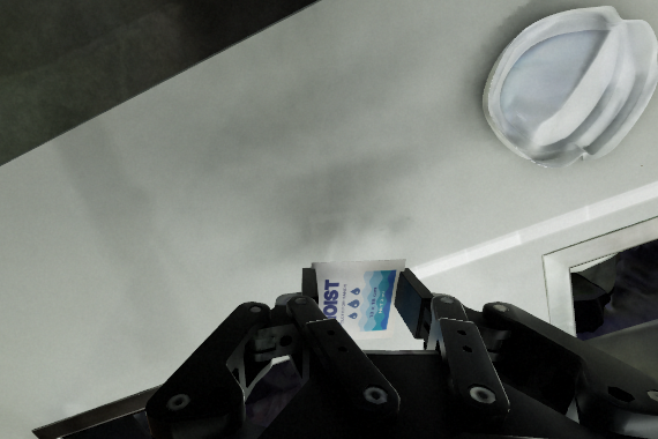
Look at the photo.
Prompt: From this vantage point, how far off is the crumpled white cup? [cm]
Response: ~17.2 cm

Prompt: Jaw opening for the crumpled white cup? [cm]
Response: ~9.1 cm

